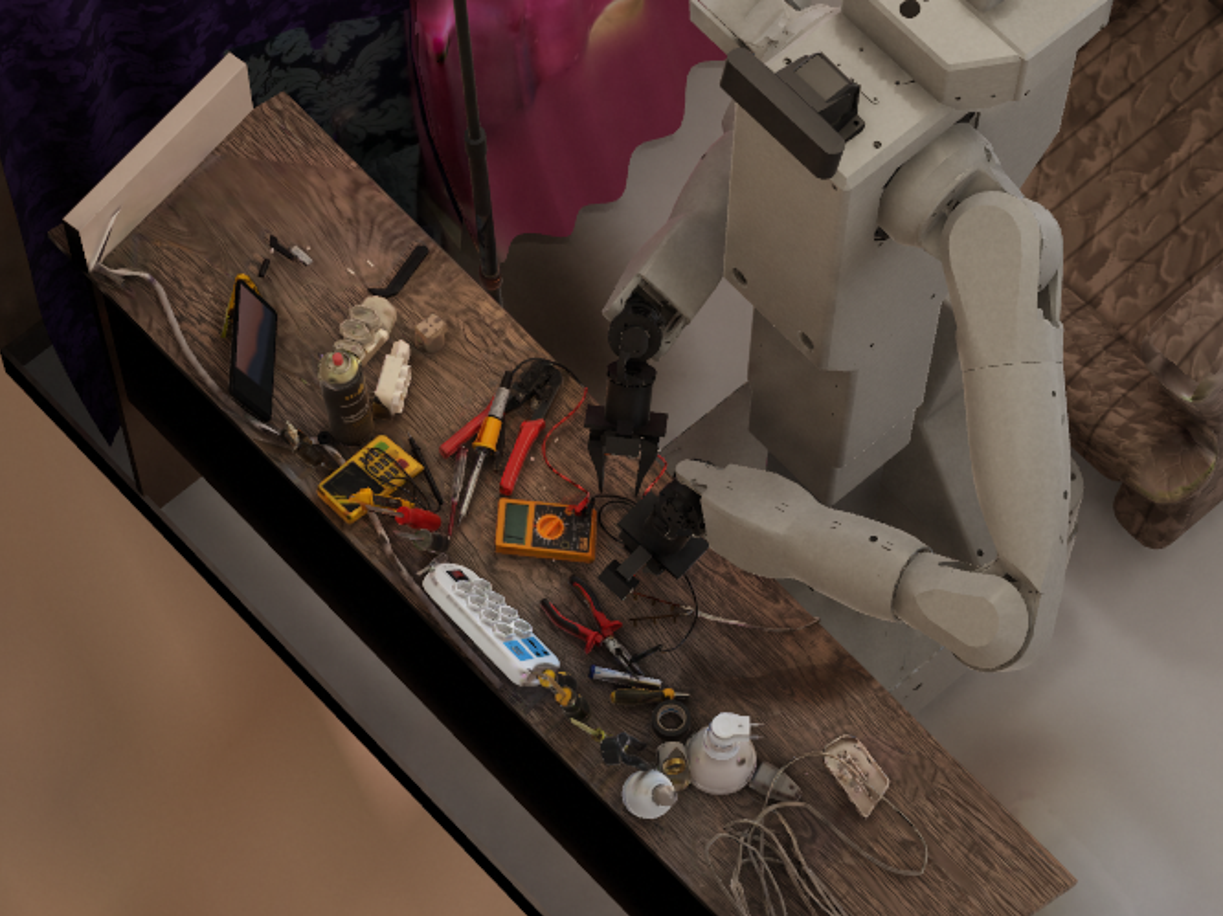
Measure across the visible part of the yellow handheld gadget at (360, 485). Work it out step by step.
Real span ≈ 12.2 cm
Edges: (332, 509), (403, 450)
Span in the image = sqrt((403 - 332)^2 + (509 - 450)^2) = 92 px
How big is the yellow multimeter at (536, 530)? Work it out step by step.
Real span ≈ 12.9 cm
Edges: (495, 530), (596, 530)
Span in the image = 596 - 495 = 101 px
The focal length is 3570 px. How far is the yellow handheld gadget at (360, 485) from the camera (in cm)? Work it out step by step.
Depth = focal length * real span / span in the image = 3570 * 12.2 / 92 = 473.4 cm
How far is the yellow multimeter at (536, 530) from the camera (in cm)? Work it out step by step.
Depth = focal length * real span / span in the image = 3570 * 12.9 / 101 = 456.0 cm
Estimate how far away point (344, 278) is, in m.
4.72
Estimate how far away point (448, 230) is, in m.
5.58
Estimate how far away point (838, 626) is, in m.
5.05
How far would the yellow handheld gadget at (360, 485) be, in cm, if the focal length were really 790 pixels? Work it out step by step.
Depth = focal length * real span / span in the image = 790 * 12.2 / 92 = 104.8 cm
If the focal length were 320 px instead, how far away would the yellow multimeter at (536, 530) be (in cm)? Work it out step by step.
Depth = focal length * real span / span in the image = 320 * 12.9 / 101 = 40.9 cm
